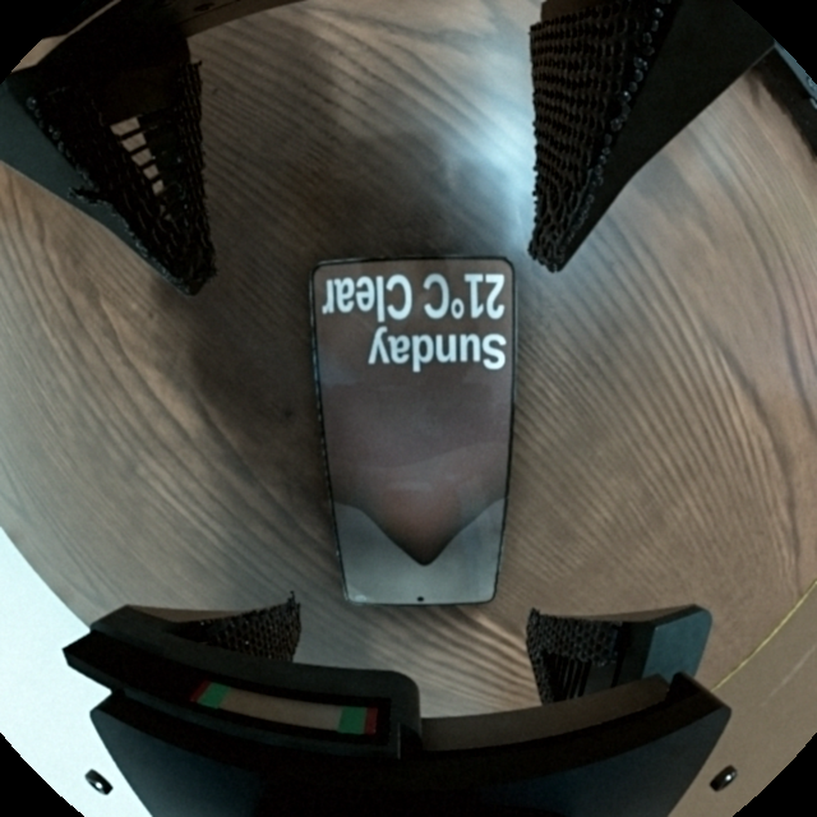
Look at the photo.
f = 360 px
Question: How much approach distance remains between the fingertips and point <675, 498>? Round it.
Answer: Point <675, 498> is 0.03 m ahead.

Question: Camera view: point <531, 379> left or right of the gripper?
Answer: Right!

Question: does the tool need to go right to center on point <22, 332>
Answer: No.

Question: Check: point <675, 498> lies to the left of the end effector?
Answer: No.

